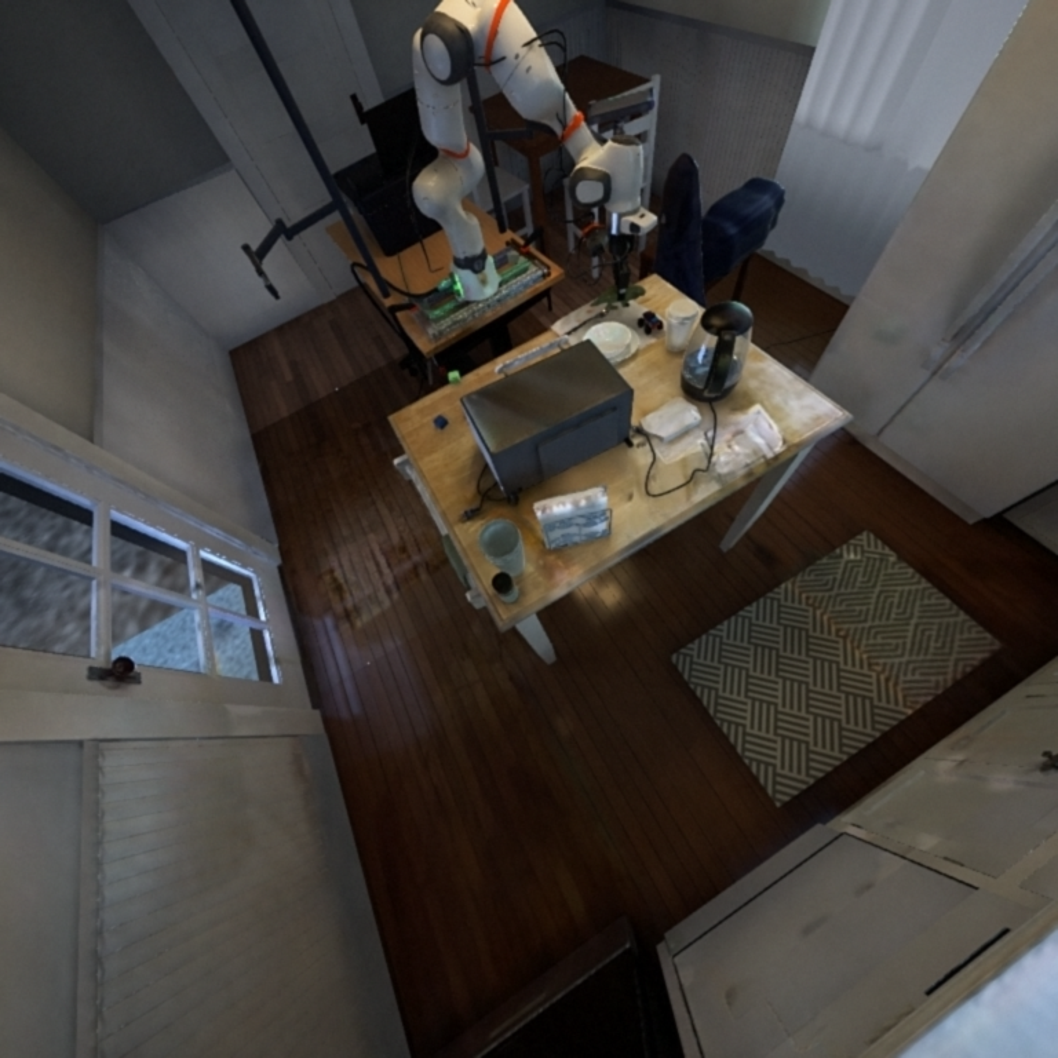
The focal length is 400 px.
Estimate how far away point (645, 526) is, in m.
0.966
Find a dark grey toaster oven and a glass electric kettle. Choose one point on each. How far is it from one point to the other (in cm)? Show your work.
Dark grey toaster oven: pixel (577, 398), depth: about 90.8 cm
Glass electric kettle: pixel (722, 361), depth: about 92.2 cm
Gap in the image plane: about 34.6 cm
Depth gap = 92.2 - 90.8 = 1.4 cm
Total distance = sqrt(gap in the image plane^2 + depth gap^2) = sqrt(34.6^2 + 1.4^2) = 34.6 cm
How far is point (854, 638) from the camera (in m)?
1.581
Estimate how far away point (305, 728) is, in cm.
165.3
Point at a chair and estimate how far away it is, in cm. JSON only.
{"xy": [714, 250], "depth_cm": 180.8}
